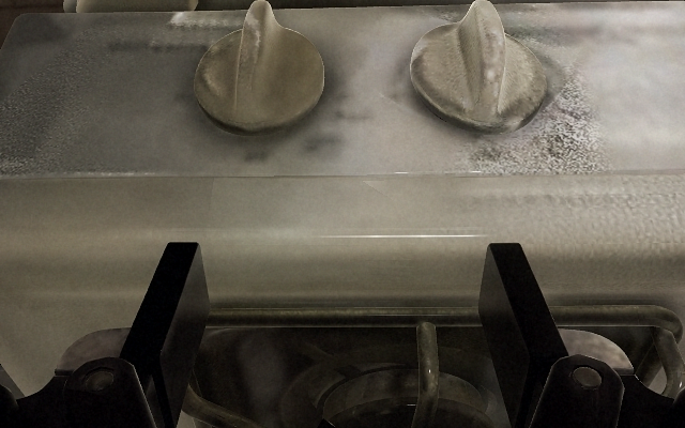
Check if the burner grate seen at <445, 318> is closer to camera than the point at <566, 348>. nope
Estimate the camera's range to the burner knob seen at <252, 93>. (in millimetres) 223 mm
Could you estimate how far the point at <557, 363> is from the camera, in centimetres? 10.4 cm
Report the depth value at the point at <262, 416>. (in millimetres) 340 mm
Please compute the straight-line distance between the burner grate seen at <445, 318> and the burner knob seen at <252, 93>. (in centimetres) 11.7 cm
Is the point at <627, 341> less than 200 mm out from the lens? nope
